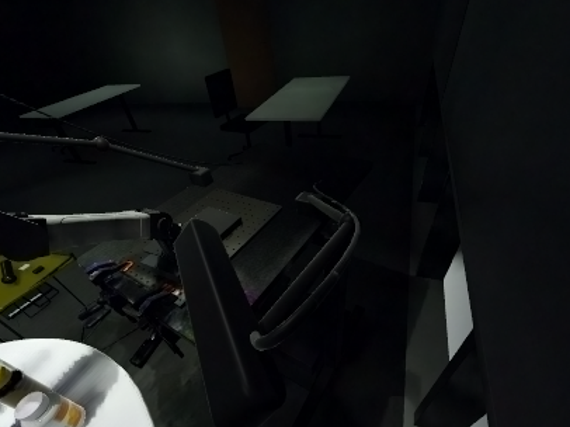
Input: which is nearer, the point at column 261, row 247 or the point at column 344, row 346
Output: point at column 261, row 247
Input: Could you work out the distance between the point at column 296, row 392 and the point at column 261, row 247? [cm] Digits only.
Output: 105
Input: Find the distance between the point at column 296, row 392 and the camera. [cm] Digits only.
Output: 134
